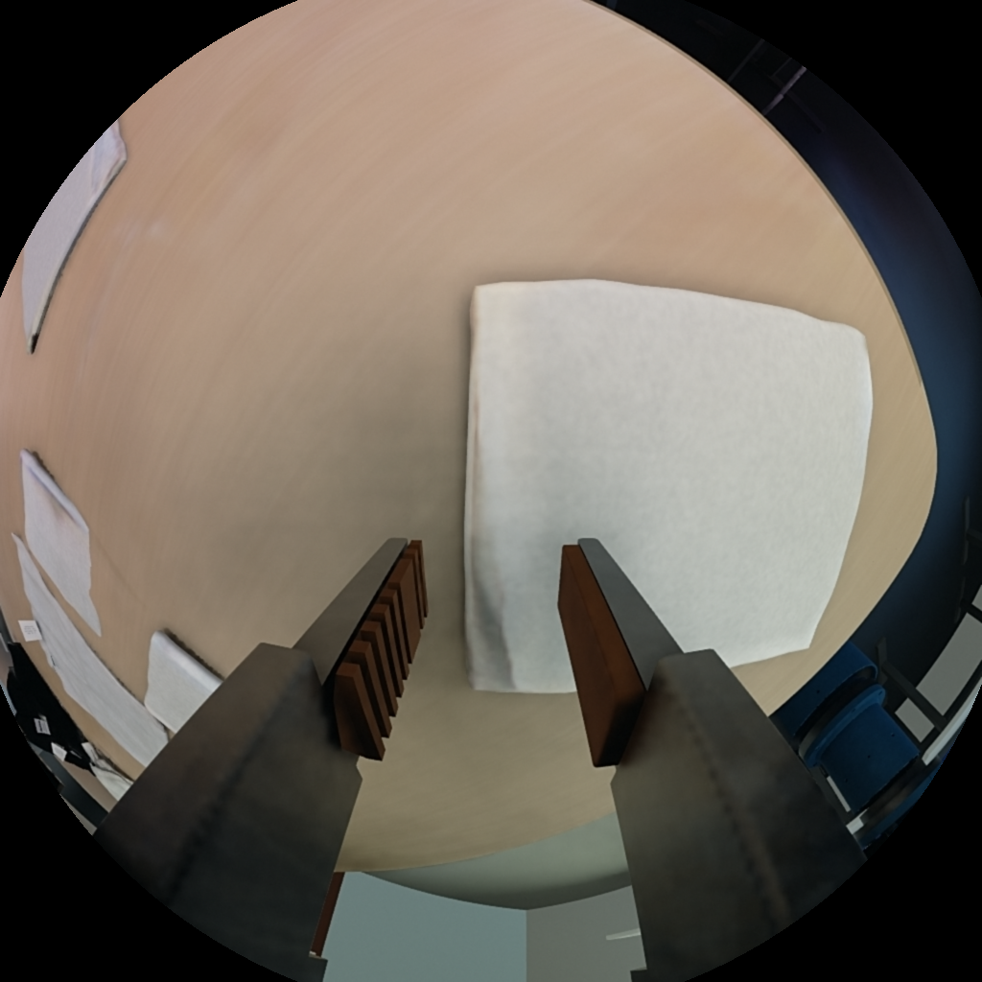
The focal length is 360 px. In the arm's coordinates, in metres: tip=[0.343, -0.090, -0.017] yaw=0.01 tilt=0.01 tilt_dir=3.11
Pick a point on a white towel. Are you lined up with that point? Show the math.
White towel: pixel (153, 723)
Going straight down, the gripper lands at: (496, 512)
Error right in the picture ≈ -0.316 m
Error up in the picture ≈ -0.220 m
Picture right, in the arm's axes = (cos(yaw), sin(yaw)) = (cos(0.01), sin(0.01)) = (1.000, 0.010)
Picture up, in the arm's axes = (-sin(yaw), cos(yaw)) = (-0.010, 1.000)
Move = error right × picture right + error up × picture up = -0.316 × (1.000, 0.010) + (-0.220) × (-0.010, 1.000) = (-0.314, -0.223) m
Goal = tip + move = (0.343, -0.090) + (-0.314, -0.223) = (0.029, -0.313) m
Distance to move = √((-0.314)² + (-0.223)²) = 0.385 m
Lined up (within 0.02 m)? 0.385 ≥ 0.02, so no
